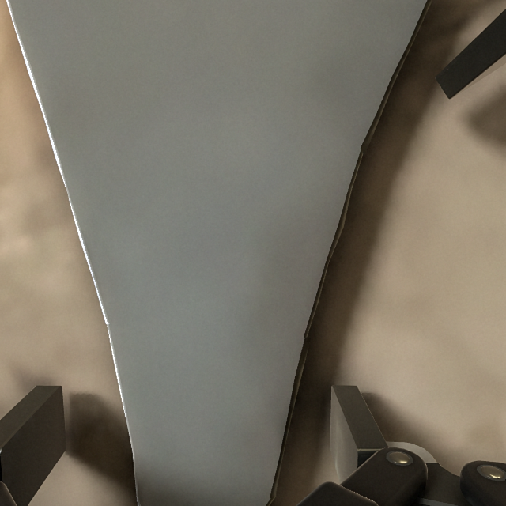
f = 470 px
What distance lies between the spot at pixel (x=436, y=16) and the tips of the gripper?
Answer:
About 152 millimetres straight-line.
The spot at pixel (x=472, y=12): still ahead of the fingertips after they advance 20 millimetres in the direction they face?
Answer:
no
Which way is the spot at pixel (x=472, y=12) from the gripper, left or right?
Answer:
For the spot at pixel (x=472, y=12), it's right.
